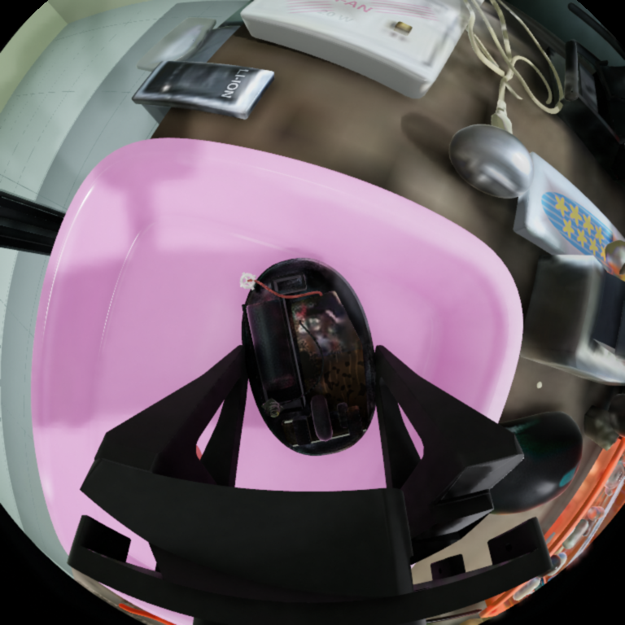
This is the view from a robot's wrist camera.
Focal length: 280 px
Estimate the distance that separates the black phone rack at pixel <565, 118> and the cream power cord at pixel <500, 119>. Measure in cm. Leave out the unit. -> 9.9
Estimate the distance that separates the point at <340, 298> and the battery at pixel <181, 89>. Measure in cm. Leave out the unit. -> 15.7
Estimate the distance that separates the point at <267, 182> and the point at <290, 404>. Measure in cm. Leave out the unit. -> 9.4
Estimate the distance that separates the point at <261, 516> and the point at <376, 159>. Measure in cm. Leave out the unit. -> 15.3
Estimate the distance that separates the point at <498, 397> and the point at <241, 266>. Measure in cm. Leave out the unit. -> 12.8
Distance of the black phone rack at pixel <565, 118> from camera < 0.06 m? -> no
